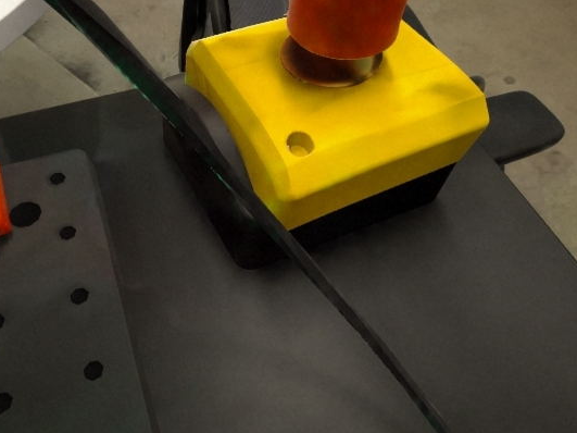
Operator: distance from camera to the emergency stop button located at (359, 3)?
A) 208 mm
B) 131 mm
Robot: B
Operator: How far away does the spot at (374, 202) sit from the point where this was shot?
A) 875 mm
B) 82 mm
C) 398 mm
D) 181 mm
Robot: D
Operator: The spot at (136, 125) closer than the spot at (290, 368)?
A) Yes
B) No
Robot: B
